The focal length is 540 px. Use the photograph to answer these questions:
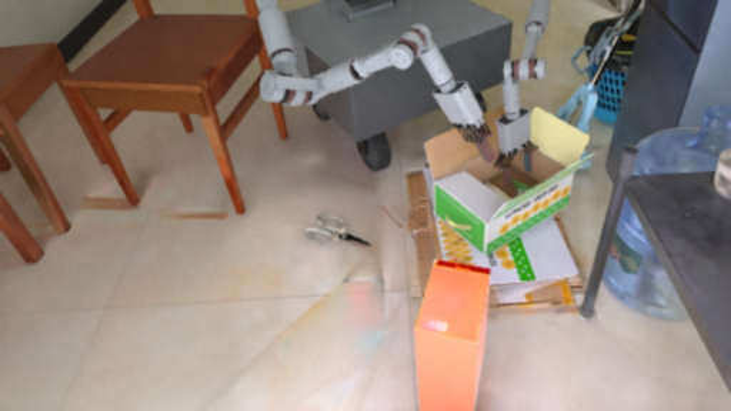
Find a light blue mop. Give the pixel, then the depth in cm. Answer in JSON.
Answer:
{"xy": [607, 47], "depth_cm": 149.4}

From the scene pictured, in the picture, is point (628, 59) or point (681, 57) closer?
point (681, 57)

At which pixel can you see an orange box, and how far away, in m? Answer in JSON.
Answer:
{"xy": [466, 306], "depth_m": 0.954}

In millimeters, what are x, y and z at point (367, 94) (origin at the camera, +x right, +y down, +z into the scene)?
(6, -300, 1459)

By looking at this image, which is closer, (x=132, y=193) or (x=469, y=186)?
(x=469, y=186)

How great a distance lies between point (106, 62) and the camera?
1.513m

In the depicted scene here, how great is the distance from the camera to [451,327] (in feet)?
3.041

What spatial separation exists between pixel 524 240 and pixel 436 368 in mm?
525

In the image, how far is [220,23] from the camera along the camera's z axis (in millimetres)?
1641

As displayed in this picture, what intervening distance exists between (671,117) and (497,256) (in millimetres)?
502

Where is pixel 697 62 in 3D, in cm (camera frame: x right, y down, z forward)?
(67.1, -29.0, 108.7)

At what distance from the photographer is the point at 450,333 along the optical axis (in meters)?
0.919

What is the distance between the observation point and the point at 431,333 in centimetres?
92.5

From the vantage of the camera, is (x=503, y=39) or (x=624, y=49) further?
(x=624, y=49)

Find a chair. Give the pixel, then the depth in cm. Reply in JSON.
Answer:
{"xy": [204, 52], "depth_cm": 149.6}

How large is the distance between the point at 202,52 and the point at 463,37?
2.417 ft

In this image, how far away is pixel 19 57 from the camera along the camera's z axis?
160.0cm

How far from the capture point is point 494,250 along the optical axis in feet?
4.466

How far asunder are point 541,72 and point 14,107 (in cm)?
140.1

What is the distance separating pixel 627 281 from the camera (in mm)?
1210
